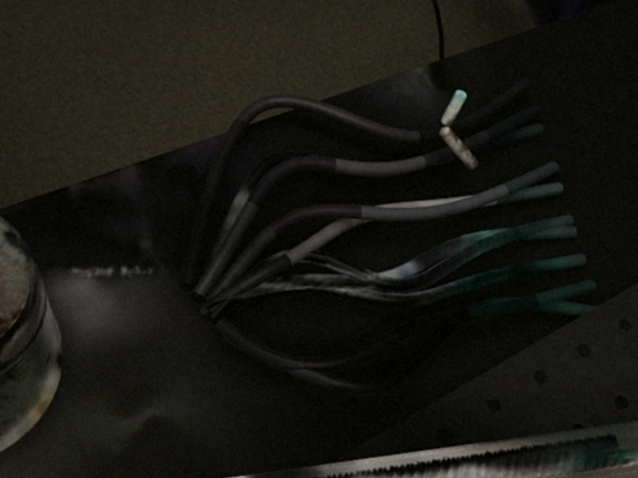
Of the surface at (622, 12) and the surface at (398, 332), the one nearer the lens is the surface at (398, 332).
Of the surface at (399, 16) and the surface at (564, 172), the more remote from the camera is the surface at (399, 16).
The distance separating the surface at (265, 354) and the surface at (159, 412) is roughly 1.6 inches.
